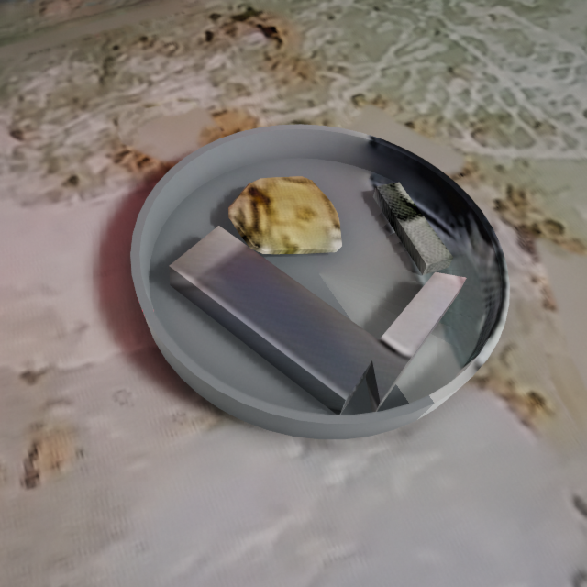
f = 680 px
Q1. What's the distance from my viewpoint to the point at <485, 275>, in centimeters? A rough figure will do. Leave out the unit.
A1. 33

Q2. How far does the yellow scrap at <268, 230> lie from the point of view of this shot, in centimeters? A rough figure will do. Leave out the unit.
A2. 33

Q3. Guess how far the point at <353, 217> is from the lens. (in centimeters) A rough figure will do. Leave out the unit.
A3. 36

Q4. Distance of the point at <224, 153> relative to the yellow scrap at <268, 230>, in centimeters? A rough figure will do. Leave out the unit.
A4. 5

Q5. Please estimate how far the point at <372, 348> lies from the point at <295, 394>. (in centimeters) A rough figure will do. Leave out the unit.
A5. 4

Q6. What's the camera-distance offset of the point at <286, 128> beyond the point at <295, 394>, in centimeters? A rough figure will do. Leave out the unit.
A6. 7

